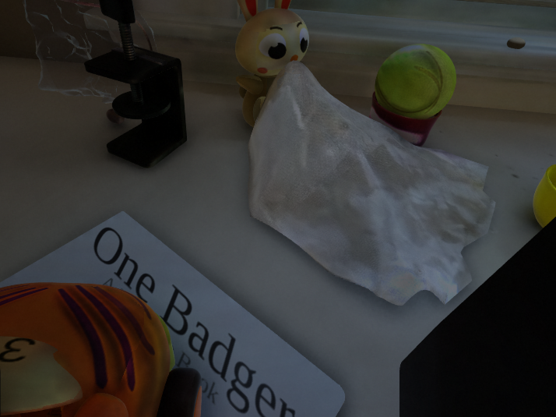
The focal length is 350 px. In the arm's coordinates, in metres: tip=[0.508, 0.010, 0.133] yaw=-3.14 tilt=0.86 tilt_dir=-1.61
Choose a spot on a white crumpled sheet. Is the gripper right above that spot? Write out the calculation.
White crumpled sheet: pixel (392, 227)
Where the gripper would land: below the picture
Offset right in the picture ≈ 0.097 m
Offset up in the picture ≈ 0.124 m
Picture right, in the arm's axes = (cos(yaw), sin(yaw)) = (cos(-3.14), sin(-3.14)) = (-1.000, -0.002)
Picture up, in the arm's axes = (-sin(yaw), cos(yaw)) = (0.002, -1.000)
Move = offset right * picture right + offset up * picture up = 0.097 * (-1.000, -0.002) + 0.124 * (0.002, -1.000) = (-0.097, -0.124) m
Target = tip + move = (0.508, 0.010) + (-0.097, -0.124) = (0.411, -0.114) m
Distance to move = sqrt((-0.097)^2 + (-0.124)^2) = 0.157 m
Lined up (within 0.02 m)? 0.157 >= 0.02, so no
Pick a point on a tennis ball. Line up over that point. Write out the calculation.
Tennis ball: pixel (408, 75)
Where the gripper would land: below the picture
Offset right in the picture ≈ 0.126 m
Offset up in the picture ≈ 0.236 m
Picture right, in the arm's axes = (cos(yaw), sin(yaw)) = (cos(-3.14), sin(-3.14)) = (-1.000, -0.002)
Picture up, in the arm's axes = (-sin(yaw), cos(yaw)) = (0.002, -1.000)
Move = offset right * picture right + offset up * picture up = 0.126 * (-1.000, -0.002) + 0.236 * (0.002, -1.000) = (-0.126, -0.236) m
Target = tip + move = (0.508, 0.010) + (-0.126, -0.236) = (0.382, -0.226) m
Distance to move = sqrt((-0.126)^2 + (-0.236)^2) = 0.268 m
Lined up before the move (within 0.02 m)? 0.268 >= 0.02, so no
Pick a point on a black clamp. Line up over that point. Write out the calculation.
Black clamp: pixel (144, 69)
Where the gripper would land: below the picture
Offset right in the picture ≈ -0.066 m
Offset up in the picture ≈ 0.210 m
Picture right, in the arm's axes = (cos(yaw), sin(yaw)) = (cos(-3.14), sin(-3.14)) = (-1.000, -0.002)
Picture up, in the arm's axes = (-sin(yaw), cos(yaw)) = (0.002, -1.000)
Move = offset right * picture right + offset up * picture up = -0.066 * (-1.000, -0.002) + 0.210 * (0.002, -1.000) = (0.066, -0.210) m
Target = tip + move = (0.508, 0.010) + (0.066, -0.210) = (0.574, -0.200) m
Distance to move = sqrt(0.066^2 + (-0.210)^2) = 0.220 m
Lined up before the move (within 0.02 m)? 0.220 >= 0.02, so no
